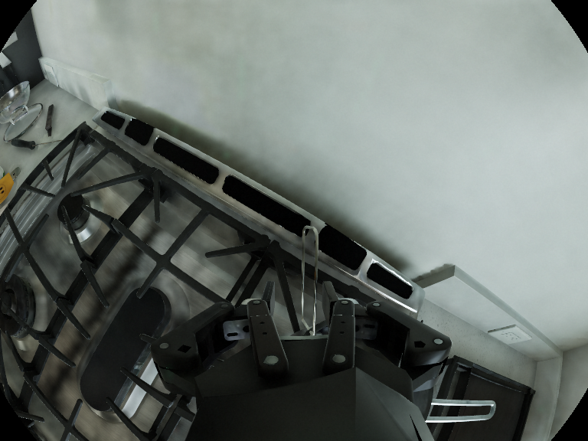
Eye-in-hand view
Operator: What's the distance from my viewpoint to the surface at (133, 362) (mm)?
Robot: 222 mm.
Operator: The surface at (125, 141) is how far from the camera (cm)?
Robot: 32.7 cm.
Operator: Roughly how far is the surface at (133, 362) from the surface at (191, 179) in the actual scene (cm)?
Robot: 28.0 cm.
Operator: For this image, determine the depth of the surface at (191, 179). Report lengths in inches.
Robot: 12.6 in.
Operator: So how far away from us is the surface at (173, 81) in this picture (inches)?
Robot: 11.0 in.
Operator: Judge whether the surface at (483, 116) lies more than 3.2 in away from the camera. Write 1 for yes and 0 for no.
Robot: 1
